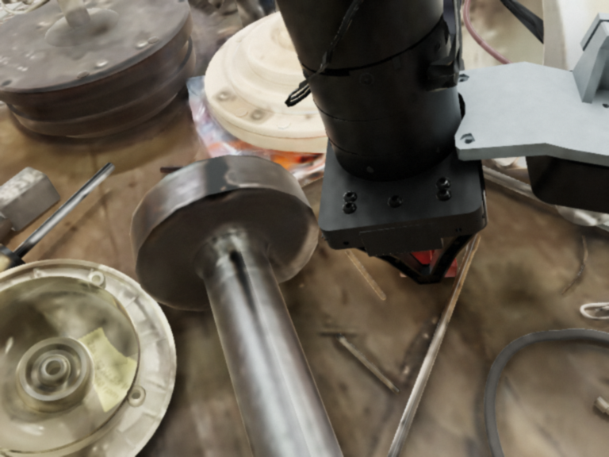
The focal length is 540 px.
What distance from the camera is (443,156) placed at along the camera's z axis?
221 millimetres

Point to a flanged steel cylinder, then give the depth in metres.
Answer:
(183, 262), 0.278 metres

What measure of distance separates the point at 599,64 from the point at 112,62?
31.3cm

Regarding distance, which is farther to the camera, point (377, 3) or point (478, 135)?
point (478, 135)

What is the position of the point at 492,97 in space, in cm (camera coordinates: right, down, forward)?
(7.8, -5.4, 22.4)

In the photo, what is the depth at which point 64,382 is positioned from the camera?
0.273 metres

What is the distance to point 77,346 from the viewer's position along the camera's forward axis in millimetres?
279

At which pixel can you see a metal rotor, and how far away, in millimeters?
(15, 261), 328 millimeters

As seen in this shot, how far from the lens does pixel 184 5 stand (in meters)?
0.434

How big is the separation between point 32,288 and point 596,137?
268 mm

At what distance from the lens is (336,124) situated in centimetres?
21.2

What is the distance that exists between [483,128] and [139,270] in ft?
0.576

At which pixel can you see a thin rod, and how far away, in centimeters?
(439, 333), 28.0 centimeters

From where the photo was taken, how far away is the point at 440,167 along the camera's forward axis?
0.723 ft

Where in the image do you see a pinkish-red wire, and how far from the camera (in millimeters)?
(476, 36), 277 millimeters

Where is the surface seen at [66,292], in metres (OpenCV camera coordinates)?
(-0.127, 0.034, 0.289)

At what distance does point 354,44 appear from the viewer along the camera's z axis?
0.583ft

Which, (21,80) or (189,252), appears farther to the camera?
(21,80)

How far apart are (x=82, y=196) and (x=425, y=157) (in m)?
0.253

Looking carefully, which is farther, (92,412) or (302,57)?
(92,412)

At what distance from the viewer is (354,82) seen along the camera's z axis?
7.46 inches
